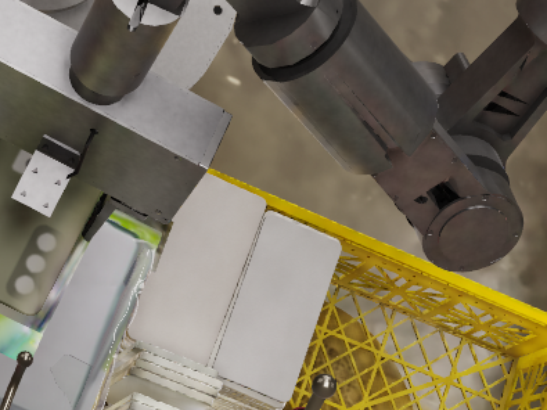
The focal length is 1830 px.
Prompt: Whats the length of the white rectangular slab near <287, 284>
In metres, please.
Response: 0.15 meters

Prompt: Estimate the white rectangular slab near <287, 284>'s real width, not how big it looks in the image. In metres, please.
Response: 0.07 meters

Prompt: How far back from the lens is the white rectangular slab near <287, 284>, in metres?
Response: 1.55 meters

